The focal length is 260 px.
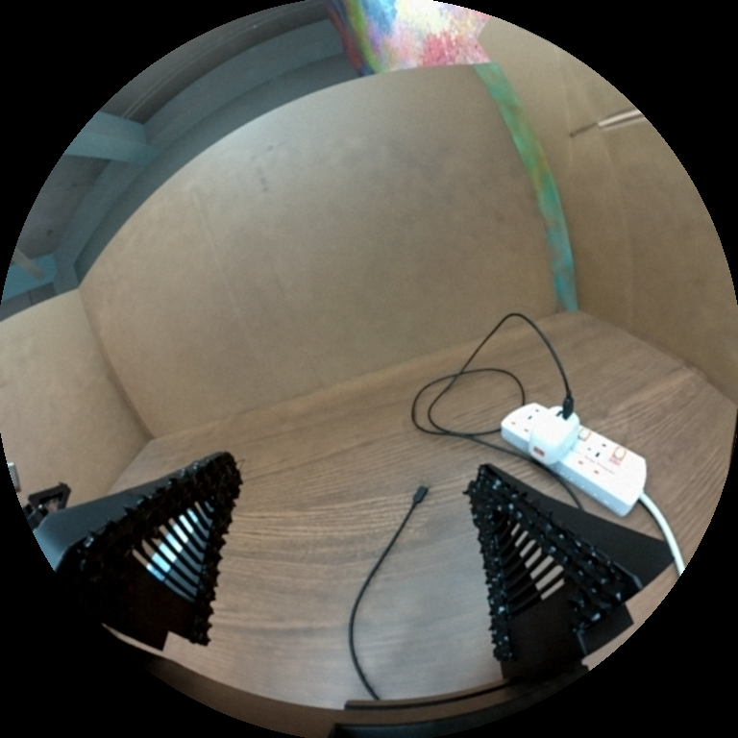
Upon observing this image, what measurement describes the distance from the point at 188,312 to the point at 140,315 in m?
0.224

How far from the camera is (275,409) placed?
0.637m

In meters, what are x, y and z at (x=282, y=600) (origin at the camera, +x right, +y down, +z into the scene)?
(-0.097, 0.259, 0.195)

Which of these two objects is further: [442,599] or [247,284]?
[247,284]

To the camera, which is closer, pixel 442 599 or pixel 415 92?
pixel 442 599

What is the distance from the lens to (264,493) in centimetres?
36.8

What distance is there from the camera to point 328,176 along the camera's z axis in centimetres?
45.0

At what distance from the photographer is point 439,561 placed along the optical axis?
0.653 ft

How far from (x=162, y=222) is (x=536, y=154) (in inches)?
38.96

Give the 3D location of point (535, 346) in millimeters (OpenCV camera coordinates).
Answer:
(352, -48, 466)

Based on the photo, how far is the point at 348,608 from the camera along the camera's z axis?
0.176 m

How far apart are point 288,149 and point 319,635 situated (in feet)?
2.680

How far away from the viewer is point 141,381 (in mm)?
673

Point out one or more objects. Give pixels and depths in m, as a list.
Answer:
- white socket strip (618, 467): 0.163 m
- white charger plug (553, 441): 0.205 m

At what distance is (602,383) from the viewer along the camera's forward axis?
0.295 metres

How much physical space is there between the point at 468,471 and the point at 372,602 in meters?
0.191

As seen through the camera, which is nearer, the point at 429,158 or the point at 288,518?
the point at 288,518

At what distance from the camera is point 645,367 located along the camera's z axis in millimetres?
263
